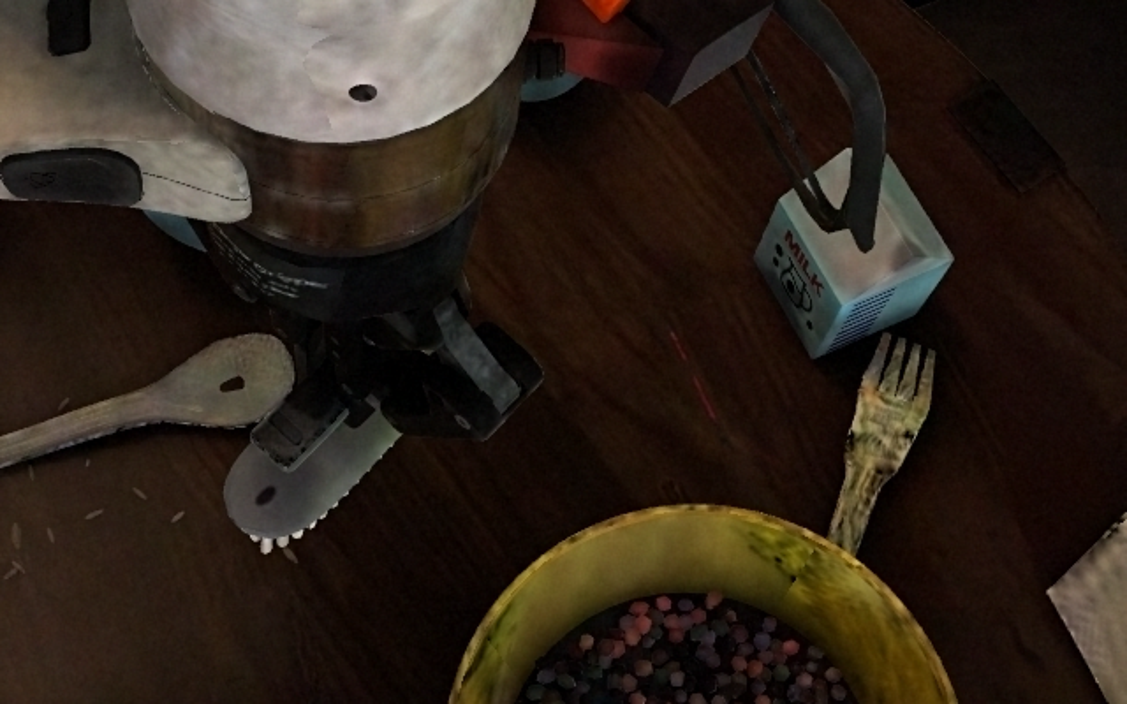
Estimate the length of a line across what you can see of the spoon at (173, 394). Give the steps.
Actual size: about 9.2 cm
Endpoints: (49, 419), (294, 370)
Size in pixels = sqrt((294 - 49)^2 + (419 - 370)^2) = 250 px
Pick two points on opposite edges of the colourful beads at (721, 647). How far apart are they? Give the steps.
Actual size: about 6.2 cm
Endpoints: (650, 647), (825, 647)
Size in pixels = 825 - 650 = 175 px
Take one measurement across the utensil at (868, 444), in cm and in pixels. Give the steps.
Actual size: about 2.3 cm
Endpoints: (847, 437), (904, 456)
Size in pixels = sqrt((904 - 847)^2 + (456 - 437)^2) = 60 px
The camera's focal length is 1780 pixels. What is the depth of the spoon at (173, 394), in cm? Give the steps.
Distance from the camera = focal length * actual size / size in pixels = 1780 * 9.2 / 250 = 65.5 cm
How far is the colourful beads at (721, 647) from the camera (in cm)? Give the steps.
Distance from the camera = focal length * actual size / size in pixels = 1780 * 6.2 / 175 = 63.1 cm
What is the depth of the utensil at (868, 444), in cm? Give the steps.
Distance from the camera = focal length * actual size / size in pixels = 1780 * 2.3 / 60 = 68.2 cm
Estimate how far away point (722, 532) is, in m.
0.620
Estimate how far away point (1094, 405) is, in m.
0.720
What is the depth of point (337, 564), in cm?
66.1
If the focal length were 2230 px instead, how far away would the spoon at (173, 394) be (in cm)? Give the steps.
Distance from the camera = focal length * actual size / size in pixels = 2230 * 9.2 / 250 = 82.1 cm
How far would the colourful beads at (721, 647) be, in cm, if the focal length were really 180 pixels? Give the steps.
Distance from the camera = focal length * actual size / size in pixels = 180 * 6.2 / 175 = 6.4 cm
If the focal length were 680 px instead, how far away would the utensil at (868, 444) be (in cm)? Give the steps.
Distance from the camera = focal length * actual size / size in pixels = 680 * 2.3 / 60 = 26.1 cm
